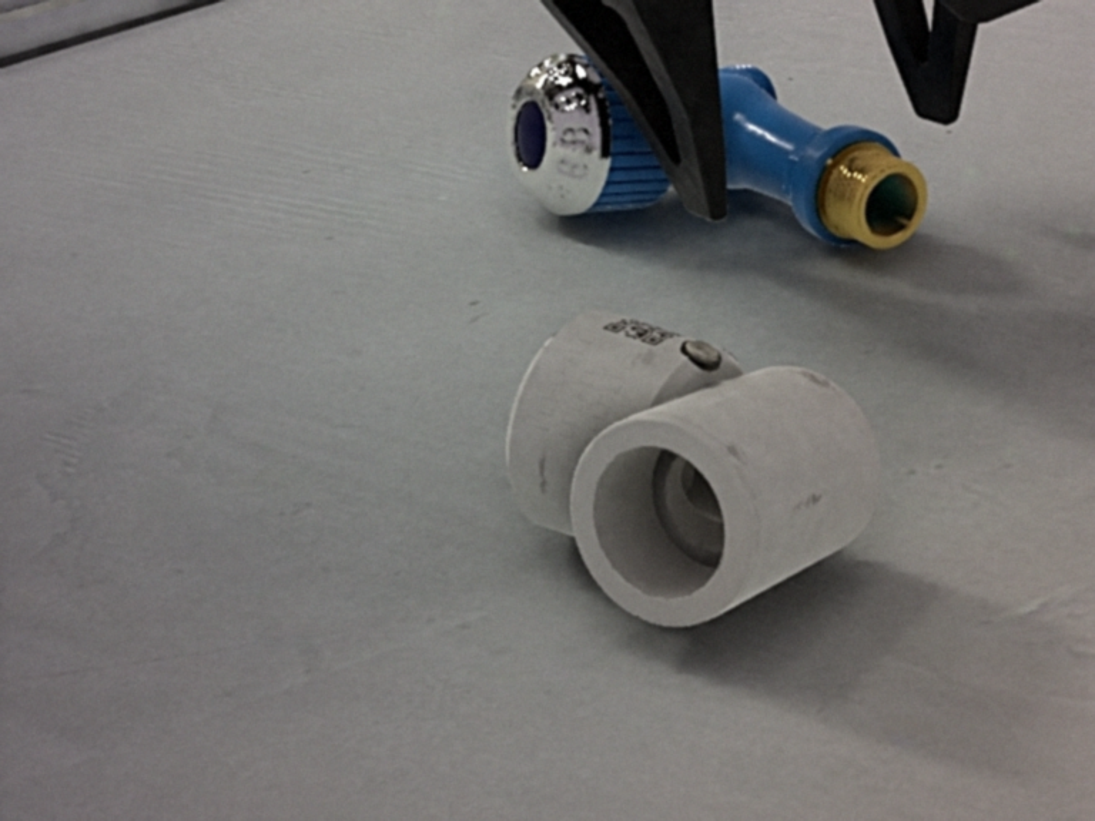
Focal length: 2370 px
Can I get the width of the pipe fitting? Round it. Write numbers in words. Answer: Six centimetres
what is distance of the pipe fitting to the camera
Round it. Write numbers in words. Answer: Thirty-six centimetres
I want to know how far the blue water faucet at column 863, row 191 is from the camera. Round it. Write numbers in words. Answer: Fifty-three centimetres
